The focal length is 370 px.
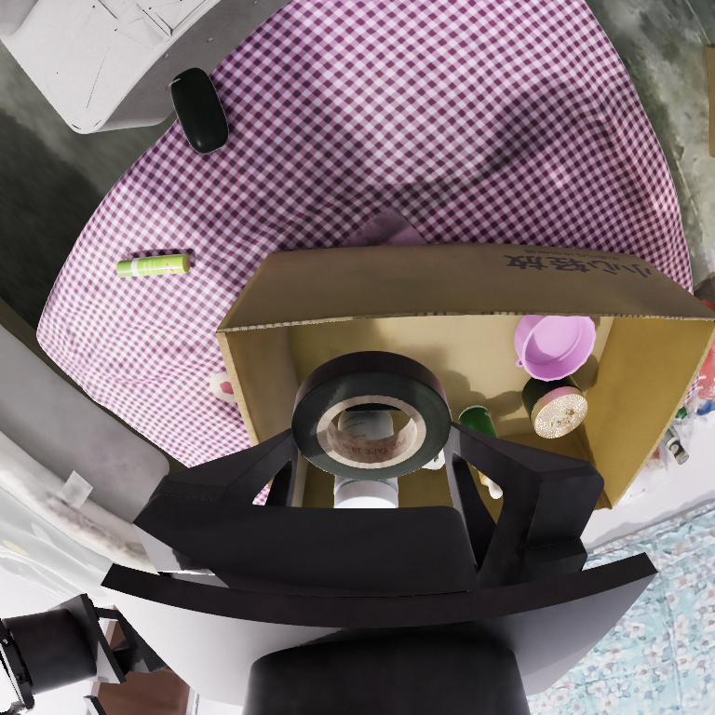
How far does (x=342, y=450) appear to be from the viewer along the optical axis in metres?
0.152

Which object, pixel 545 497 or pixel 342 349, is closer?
pixel 545 497

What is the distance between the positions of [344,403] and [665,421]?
9.78 inches

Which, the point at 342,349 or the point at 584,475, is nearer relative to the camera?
the point at 584,475

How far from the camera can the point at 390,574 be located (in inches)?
2.19

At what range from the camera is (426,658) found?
0.139 ft

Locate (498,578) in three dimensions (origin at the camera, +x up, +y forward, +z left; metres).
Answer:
(-0.063, 0.086, -0.040)

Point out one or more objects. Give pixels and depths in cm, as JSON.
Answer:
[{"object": "black tape roll", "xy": [344, 453], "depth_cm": 15.2}, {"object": "black case", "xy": [186, 101], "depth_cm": 17.3}, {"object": "black jar", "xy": [536, 385], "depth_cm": 29.8}]

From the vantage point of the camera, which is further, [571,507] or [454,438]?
[454,438]

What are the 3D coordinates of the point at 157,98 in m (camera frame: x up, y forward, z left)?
(0.384, 0.394, 0.296)

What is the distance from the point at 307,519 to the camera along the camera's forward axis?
2.68 inches

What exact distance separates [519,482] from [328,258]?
187 mm

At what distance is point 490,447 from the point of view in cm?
10.0

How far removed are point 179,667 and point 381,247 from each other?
24.6cm

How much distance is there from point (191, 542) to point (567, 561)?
0.089 m

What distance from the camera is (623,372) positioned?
26.2 cm

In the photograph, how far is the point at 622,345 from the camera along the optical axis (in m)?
0.263

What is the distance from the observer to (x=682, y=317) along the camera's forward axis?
152mm
